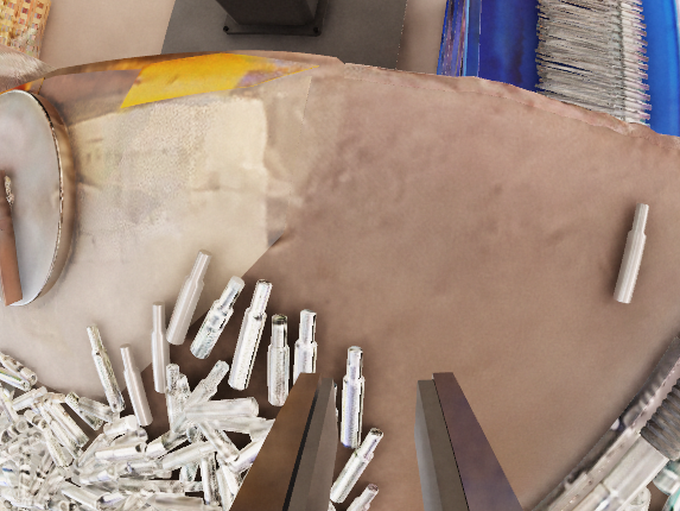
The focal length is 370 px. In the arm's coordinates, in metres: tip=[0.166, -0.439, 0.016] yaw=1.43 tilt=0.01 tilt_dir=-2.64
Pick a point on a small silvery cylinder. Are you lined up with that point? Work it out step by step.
Small silvery cylinder: at (101, 363)
Spot straight below the gripper: (378, 296)
Offset right in the image ≈ -0.143 m
Offset up in the image ≈ -0.036 m
Image right, in the arm's axes = (cos(yaw), sin(yaw)) = (cos(1.43), sin(1.43)) = (0.140, 0.990)
Image up, in the arm's axes = (-sin(yaw), cos(yaw)) = (-0.990, 0.140)
Move = offset right × image right + offset up × image up = -0.143 × (0.140, 0.990) + (-0.036) × (-0.990, 0.140) = (0.016, -0.147) m
Target = tip + move = (0.166, -0.439) + (0.016, -0.147) = (0.182, -0.586) m
Length of the move = √(0.016² + (-0.147)²) = 0.148 m
Lined up (within 0.02 m)? 0.148 ≥ 0.02, so no
